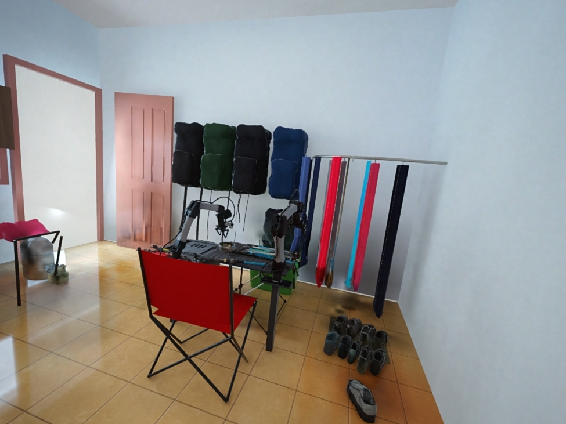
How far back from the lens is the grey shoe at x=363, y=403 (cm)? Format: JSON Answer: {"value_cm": 132}
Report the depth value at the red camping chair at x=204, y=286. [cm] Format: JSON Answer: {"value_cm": 118}
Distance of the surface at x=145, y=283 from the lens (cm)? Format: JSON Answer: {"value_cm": 129}
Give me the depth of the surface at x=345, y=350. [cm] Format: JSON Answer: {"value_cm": 173}
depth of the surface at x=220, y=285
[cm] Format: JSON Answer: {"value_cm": 117}
